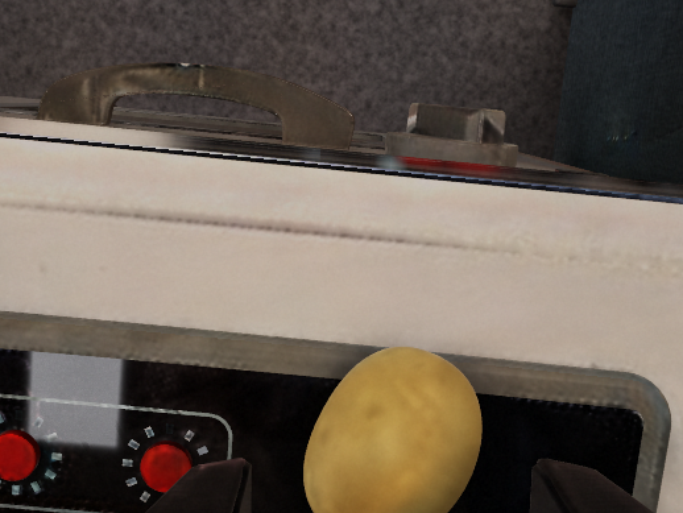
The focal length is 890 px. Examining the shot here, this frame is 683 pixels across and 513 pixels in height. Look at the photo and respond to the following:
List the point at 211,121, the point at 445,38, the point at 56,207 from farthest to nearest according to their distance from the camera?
the point at 445,38 → the point at 211,121 → the point at 56,207

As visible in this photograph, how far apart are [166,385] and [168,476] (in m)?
0.022

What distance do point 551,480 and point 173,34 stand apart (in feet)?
2.419

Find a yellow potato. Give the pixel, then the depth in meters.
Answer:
(392,464), 0.188 meters

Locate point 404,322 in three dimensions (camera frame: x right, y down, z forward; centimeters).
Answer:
(1.5, 1.6, 21.9)

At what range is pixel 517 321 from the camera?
0.219 m

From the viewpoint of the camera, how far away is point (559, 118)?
2.735 feet

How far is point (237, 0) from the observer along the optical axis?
82.2cm

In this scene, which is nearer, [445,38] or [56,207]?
[56,207]

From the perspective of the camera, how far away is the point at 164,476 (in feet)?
0.711

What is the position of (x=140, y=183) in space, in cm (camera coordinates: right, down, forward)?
(-4.8, -1.7, 21.2)

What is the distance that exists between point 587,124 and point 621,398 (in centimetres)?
56.3

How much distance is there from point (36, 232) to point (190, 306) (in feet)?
0.134

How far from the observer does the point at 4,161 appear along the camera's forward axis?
8.27 inches

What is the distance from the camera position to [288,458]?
220mm

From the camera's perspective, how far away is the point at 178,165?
211 millimetres

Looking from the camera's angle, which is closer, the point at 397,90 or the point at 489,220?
the point at 489,220

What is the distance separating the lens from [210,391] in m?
0.216
